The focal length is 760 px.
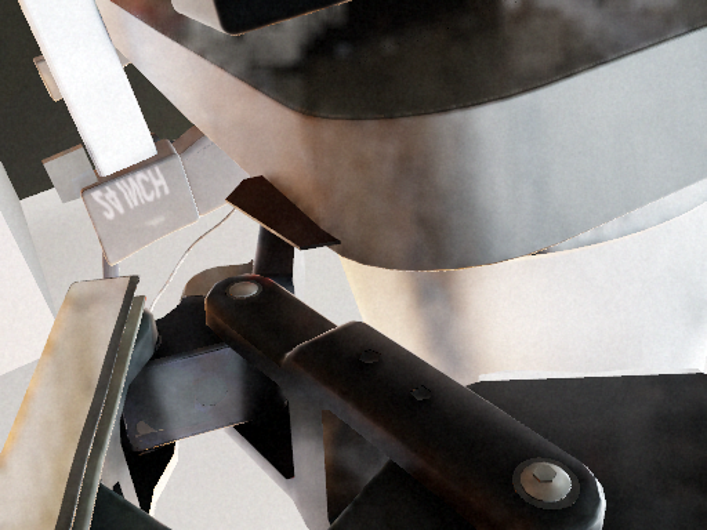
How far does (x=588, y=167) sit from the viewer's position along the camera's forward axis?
0.250 ft

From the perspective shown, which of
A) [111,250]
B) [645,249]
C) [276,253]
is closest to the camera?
[645,249]

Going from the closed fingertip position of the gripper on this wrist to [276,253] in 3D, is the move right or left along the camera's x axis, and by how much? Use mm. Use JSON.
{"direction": "left", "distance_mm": 44}

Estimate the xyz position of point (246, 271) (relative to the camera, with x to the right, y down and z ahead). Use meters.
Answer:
(-0.018, 0.001, 0.131)

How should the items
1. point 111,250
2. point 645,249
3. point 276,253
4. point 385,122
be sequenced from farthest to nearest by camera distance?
point 111,250
point 276,253
point 645,249
point 385,122

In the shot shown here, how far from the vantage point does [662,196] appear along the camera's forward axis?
82 millimetres

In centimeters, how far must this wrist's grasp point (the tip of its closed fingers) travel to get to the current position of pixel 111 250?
10.9

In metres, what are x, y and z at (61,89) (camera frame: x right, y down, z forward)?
(-0.076, -0.046, 0.199)

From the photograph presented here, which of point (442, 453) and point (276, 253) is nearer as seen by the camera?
point (442, 453)

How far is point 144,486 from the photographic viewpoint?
0.11 m

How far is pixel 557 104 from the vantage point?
2.82 inches

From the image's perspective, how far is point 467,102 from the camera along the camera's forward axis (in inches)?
2.78

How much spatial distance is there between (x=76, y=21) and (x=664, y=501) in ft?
0.58

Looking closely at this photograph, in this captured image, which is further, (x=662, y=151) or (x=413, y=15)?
(x=413, y=15)

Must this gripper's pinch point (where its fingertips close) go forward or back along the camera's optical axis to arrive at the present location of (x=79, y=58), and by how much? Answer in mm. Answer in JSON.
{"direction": "forward", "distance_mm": 26}

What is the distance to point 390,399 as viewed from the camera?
8.7cm

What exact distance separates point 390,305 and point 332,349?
29mm

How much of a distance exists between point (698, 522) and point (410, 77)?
0.181 feet

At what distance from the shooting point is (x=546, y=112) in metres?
0.07

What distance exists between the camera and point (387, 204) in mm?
77

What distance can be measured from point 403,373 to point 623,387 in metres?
0.03

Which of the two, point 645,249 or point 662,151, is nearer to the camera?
point 662,151

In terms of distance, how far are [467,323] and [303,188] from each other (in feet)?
0.13

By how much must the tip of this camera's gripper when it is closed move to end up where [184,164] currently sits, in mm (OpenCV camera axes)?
(-79, -13, 45)

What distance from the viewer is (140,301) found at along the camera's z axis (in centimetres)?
11.1

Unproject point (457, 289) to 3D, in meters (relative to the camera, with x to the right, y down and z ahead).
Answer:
(0.015, 0.004, 0.111)
